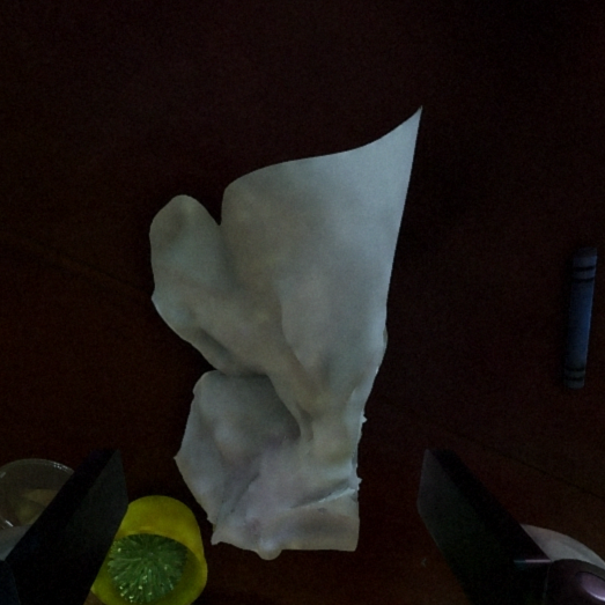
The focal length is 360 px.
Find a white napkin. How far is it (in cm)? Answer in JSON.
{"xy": [265, 442], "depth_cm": 16.0}
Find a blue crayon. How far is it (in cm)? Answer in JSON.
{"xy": [587, 277], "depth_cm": 16.6}
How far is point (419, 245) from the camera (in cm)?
16.2
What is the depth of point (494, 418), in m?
0.20
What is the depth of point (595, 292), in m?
0.18
